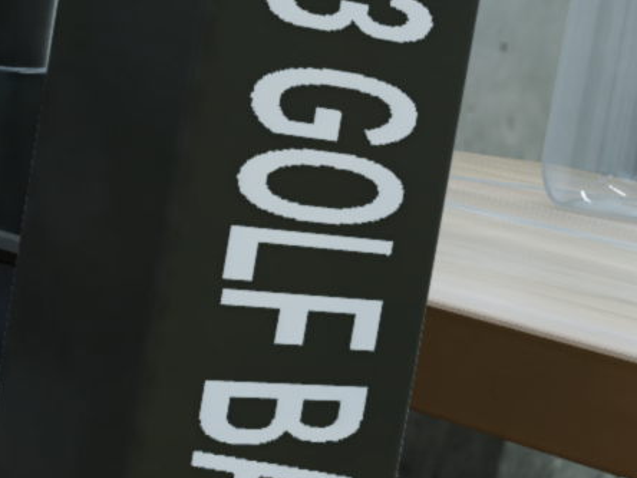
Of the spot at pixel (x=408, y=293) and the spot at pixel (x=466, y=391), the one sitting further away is the spot at pixel (x=466, y=391).
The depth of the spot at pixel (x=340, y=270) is 0.325 metres.
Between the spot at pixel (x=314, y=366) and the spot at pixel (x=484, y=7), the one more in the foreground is the spot at pixel (x=314, y=366).
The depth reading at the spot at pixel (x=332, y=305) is 0.325 metres.
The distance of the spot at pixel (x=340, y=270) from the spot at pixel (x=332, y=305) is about 0.005 metres.
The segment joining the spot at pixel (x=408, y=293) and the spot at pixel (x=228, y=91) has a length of 0.045 metres.
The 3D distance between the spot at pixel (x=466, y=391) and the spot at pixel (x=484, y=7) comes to 0.915 metres.
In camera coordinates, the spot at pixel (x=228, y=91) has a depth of 0.308 metres.
